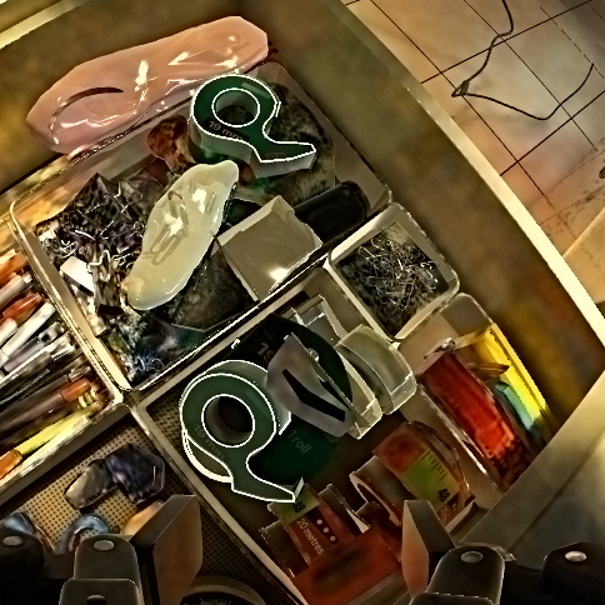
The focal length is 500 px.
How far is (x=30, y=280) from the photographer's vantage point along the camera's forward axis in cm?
31.2

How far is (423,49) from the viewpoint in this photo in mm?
1369

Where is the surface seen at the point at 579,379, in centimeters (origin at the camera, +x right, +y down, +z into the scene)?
(18.3, 5.4, 29.3)

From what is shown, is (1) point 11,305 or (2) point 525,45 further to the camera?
(2) point 525,45

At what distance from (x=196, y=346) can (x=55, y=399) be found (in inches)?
3.88

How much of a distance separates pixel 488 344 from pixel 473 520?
14.4cm

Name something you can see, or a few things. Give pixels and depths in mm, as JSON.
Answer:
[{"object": "tape packaging", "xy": [424, 466], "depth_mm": 286}]

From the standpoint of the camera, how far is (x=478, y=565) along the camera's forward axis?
0.077 m

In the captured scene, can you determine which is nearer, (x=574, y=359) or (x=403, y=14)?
(x=574, y=359)

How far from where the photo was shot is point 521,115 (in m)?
1.387

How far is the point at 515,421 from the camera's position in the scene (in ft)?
1.035

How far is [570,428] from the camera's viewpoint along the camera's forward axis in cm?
19.2

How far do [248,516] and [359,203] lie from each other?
23.2cm

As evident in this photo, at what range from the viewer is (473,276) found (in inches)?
12.91

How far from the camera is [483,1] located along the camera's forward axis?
149.1cm

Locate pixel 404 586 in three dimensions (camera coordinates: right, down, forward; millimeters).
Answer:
(73, 215, 327)

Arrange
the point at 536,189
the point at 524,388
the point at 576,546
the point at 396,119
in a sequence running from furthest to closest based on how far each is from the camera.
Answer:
the point at 536,189
the point at 524,388
the point at 396,119
the point at 576,546

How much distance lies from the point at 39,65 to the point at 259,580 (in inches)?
14.63
